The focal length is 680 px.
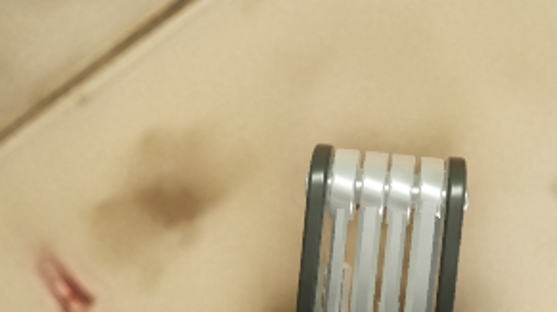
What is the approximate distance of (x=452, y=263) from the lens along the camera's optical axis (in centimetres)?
11.5

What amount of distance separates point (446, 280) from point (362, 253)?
0.050 feet

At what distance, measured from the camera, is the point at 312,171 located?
4.66 inches

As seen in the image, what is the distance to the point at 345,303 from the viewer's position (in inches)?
5.11

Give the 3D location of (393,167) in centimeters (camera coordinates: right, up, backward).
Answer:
(2.0, -0.2, -11.8)

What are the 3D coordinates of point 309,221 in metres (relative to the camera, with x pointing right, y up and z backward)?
(0.006, -0.011, -0.119)

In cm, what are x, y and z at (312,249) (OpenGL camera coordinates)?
(0.6, -1.6, -11.9)

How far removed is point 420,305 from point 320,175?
0.028 m

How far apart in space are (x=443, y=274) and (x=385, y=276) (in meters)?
0.010

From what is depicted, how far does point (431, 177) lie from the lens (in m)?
0.116

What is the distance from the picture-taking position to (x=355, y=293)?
120mm

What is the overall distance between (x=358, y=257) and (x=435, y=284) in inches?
0.61

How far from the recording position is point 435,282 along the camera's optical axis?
0.122 m

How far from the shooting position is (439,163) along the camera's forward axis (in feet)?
0.387

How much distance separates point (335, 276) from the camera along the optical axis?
4.76 inches

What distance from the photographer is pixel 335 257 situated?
4.74 inches
